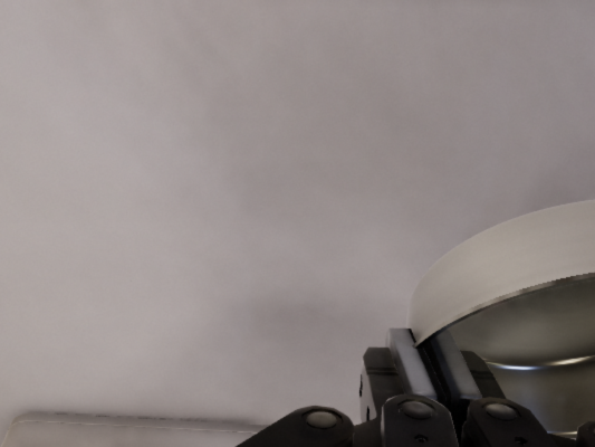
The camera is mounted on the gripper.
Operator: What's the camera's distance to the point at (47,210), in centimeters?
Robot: Around 25.8 centimeters.
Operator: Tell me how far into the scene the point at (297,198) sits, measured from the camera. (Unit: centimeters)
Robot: It's about 24.9 centimeters away.
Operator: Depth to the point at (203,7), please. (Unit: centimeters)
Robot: Maybe 20.6 centimeters.
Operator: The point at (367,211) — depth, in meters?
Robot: 0.251 meters.
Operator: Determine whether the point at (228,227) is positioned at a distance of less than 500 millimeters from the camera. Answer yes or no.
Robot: yes
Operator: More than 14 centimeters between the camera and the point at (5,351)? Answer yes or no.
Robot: yes
